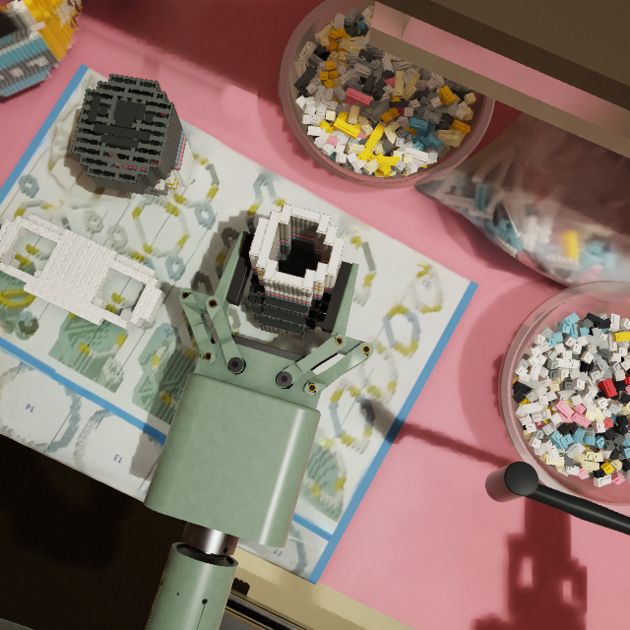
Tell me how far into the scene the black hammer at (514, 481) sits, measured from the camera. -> approximately 35.1 centimetres
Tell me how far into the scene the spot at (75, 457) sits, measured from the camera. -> approximately 54.2 centimetres
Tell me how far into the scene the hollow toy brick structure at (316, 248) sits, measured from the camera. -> approximately 49.9 centimetres
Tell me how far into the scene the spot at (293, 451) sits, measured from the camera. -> approximately 45.4 centimetres
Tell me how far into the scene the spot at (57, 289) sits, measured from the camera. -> approximately 54.7 centimetres
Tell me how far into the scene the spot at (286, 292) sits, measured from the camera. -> approximately 48.0 centimetres
